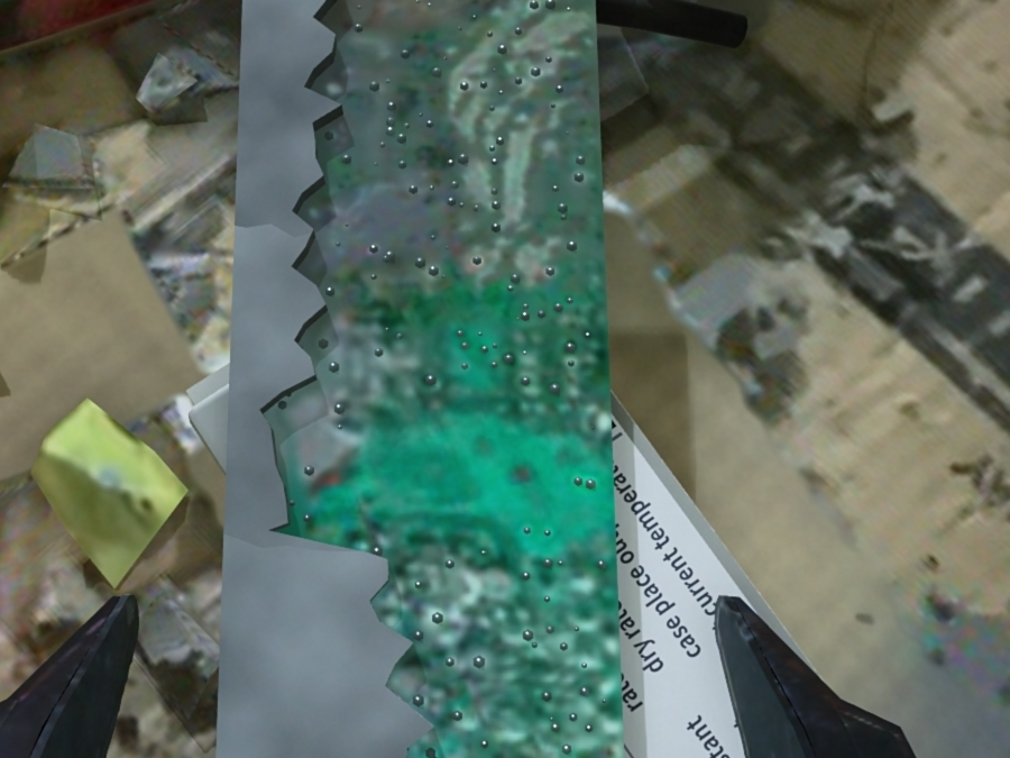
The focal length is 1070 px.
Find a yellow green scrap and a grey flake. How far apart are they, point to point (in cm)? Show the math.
Yellow green scrap: at (116, 496), depth: about 20.4 cm
Grey flake: at (36, 161), depth: about 21.8 cm
Offset in the image plane: about 7.1 cm
Depth offset = 21.8 - 20.4 = 1.4 cm
Total distance = sqrt(offset in the image plane^2 + depth offset^2) = sqrt(7.1^2 + 1.4^2) = 7.2 cm
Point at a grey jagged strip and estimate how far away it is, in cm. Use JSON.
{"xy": [306, 632], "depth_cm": 16.4}
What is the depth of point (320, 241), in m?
0.180
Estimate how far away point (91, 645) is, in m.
0.141
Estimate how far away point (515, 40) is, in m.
0.188
